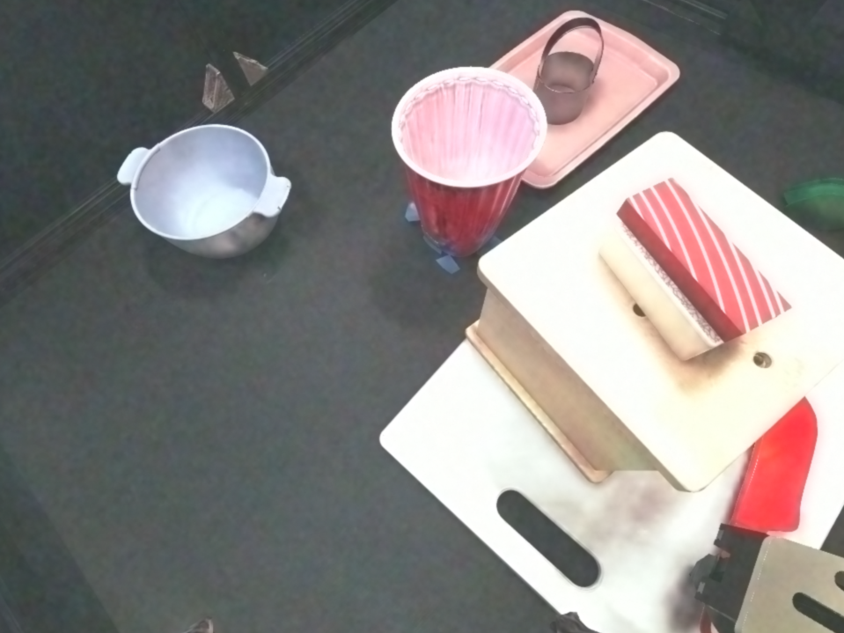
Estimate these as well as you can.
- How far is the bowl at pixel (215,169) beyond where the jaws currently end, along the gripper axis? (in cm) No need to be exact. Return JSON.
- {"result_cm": 31}
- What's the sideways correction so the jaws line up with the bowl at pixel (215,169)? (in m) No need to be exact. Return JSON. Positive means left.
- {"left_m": 0.19}
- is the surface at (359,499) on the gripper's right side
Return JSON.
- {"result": false}
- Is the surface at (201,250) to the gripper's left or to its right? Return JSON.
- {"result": "left"}
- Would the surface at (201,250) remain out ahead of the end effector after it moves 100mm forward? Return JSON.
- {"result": true}
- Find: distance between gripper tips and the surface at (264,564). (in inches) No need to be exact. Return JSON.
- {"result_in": 9}
